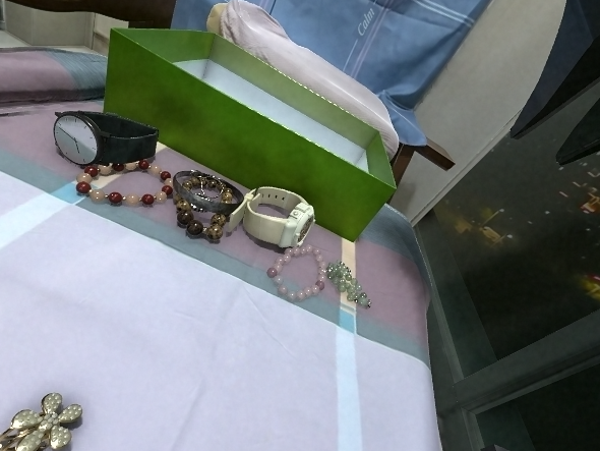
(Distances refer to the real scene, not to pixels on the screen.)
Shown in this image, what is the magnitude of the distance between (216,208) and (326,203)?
11.1cm

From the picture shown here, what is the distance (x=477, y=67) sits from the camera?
3.195 feet

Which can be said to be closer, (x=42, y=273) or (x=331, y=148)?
(x=42, y=273)

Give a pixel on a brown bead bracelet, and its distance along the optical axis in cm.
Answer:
[216, 231], 21.0 cm

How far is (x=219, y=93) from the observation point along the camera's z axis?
0.240 m

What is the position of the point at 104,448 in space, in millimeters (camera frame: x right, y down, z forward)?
(-74, 85, 112)

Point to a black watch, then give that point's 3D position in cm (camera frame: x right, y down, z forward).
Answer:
[130,135], at (-14.3, -7.6, 24.4)

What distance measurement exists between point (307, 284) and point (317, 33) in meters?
0.989

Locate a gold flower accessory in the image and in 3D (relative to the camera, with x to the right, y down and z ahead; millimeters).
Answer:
(31, 420), at (-90, 65, 99)

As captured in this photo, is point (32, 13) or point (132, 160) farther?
point (32, 13)

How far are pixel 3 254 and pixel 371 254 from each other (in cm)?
27.4

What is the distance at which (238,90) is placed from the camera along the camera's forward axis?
0.429 metres

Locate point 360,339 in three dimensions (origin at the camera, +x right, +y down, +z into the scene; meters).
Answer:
(0.045, 0.084, 0.213)

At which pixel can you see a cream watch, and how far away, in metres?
(297, 208), 0.235 metres

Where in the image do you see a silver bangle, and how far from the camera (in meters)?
(195, 200), 0.215 meters

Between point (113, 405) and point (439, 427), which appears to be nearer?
point (113, 405)

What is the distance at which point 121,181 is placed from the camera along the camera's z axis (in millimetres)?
217

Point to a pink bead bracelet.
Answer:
(307, 292)

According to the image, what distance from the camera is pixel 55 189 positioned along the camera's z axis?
186 millimetres

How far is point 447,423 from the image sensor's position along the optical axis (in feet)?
2.348

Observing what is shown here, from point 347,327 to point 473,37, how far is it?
1144mm

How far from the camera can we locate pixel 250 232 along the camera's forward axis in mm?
234

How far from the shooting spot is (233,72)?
0.418 metres
